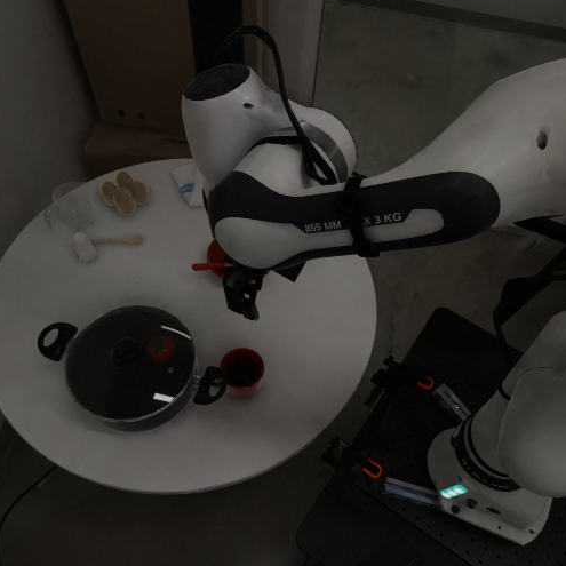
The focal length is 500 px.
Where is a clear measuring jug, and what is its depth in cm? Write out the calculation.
Pixel: (78, 210)
Opposite edges: (66, 183), (69, 224)
Apparent size = sqrt((69 - 66)^2 + (224 - 183)^2) = 41 px
True size: about 9.9 cm
Depth = focal length * true size / apparent size = 500 * 9.9 / 41 = 120.7 cm
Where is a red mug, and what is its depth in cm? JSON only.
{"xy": [224, 365], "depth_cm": 104.1}
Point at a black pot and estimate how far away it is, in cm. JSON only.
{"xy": [213, 373], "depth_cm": 98.1}
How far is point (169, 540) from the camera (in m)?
1.601
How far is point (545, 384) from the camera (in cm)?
56.7
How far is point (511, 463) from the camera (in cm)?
56.5
